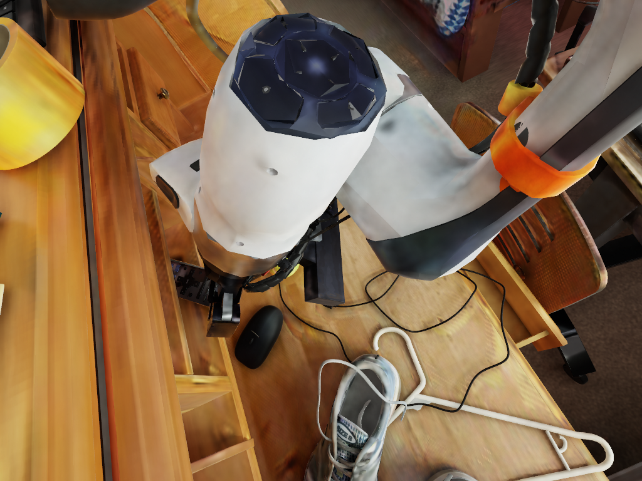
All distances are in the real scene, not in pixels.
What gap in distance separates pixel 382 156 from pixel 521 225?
1.643ft

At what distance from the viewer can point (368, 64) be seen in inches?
6.12

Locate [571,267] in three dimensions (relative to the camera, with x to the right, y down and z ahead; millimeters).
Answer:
(373, 41, 489)

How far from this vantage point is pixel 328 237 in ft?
1.066

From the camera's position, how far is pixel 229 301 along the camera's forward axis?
33.0 centimetres

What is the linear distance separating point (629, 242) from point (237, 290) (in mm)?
1277

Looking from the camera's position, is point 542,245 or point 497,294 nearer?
point 542,245

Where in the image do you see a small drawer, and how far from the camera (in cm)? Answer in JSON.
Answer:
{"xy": [148, 102], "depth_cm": 54.7}

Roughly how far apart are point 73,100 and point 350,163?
215 millimetres

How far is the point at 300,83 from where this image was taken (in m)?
0.140

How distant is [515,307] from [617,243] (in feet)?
2.463

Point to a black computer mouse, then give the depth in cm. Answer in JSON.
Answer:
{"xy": [251, 348], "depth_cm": 55.2}

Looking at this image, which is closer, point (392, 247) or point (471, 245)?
point (471, 245)

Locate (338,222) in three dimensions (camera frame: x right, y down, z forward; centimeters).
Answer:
(1.5, -1.6, 28.7)

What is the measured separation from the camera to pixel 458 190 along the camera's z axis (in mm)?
189

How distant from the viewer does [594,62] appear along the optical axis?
121 millimetres

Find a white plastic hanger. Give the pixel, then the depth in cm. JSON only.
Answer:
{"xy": [567, 474], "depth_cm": 40.8}

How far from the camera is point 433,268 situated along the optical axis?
0.215m

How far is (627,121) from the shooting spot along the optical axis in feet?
0.408

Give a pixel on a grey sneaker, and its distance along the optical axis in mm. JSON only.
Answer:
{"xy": [353, 441], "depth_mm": 392}

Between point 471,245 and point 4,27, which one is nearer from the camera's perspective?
point 471,245
